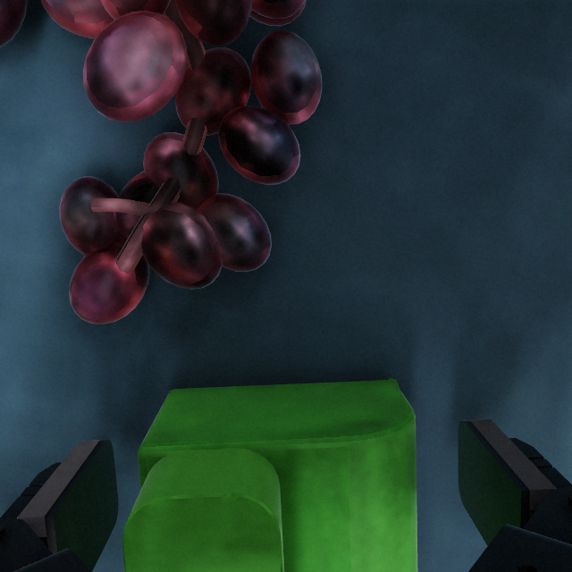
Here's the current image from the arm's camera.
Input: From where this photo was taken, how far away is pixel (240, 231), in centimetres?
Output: About 13.5 cm.
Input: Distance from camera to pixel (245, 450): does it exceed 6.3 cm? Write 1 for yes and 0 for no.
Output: 1
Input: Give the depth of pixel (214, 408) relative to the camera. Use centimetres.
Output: About 14.2 cm.
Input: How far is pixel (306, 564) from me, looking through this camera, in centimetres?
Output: About 12.6 cm.
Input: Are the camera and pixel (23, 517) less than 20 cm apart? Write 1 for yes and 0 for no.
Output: 1
